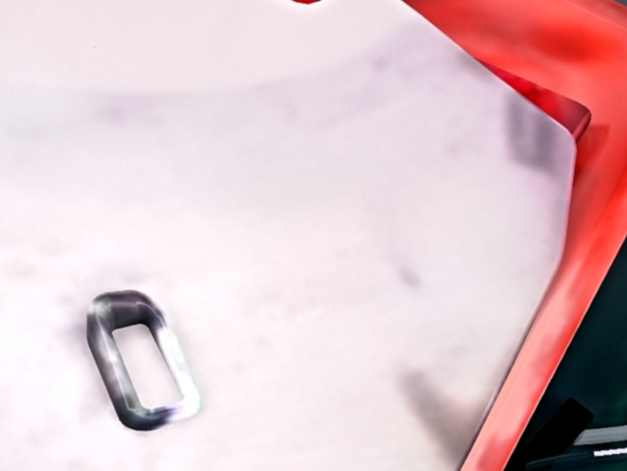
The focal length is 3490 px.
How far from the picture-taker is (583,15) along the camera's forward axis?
3.295ft

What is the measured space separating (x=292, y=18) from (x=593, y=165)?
97mm

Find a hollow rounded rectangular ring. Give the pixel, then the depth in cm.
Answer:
[103,314], 95.4 cm

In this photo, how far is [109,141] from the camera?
3.222 feet

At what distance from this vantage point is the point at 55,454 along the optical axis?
950 mm

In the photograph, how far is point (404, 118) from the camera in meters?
0.993

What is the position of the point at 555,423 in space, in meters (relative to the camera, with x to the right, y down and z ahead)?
(0.073, 0.057, 1.052)

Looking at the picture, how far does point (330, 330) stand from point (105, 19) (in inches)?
4.42

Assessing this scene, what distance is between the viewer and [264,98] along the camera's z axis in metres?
0.992

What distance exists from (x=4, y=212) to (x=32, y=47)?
0.050m

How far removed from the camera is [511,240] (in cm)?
97.8

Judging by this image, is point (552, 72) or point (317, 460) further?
point (552, 72)

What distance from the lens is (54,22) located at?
3.258 feet

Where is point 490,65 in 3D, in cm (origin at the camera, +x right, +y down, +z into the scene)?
(5.2, -5.0, 102.8)

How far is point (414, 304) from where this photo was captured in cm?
97.3

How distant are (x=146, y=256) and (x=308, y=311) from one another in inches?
1.88
